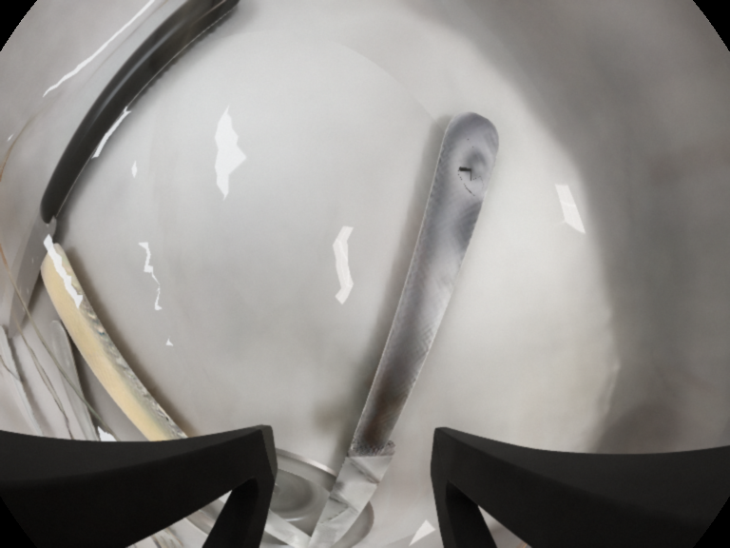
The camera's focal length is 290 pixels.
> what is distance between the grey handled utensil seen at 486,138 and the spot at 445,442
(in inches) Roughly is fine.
3 inches
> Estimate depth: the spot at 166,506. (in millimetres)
22 millimetres
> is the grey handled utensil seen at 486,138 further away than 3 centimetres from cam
yes
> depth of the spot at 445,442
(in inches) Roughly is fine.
2 inches
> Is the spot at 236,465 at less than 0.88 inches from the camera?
no
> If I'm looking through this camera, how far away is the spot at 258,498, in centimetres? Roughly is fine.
5 centimetres
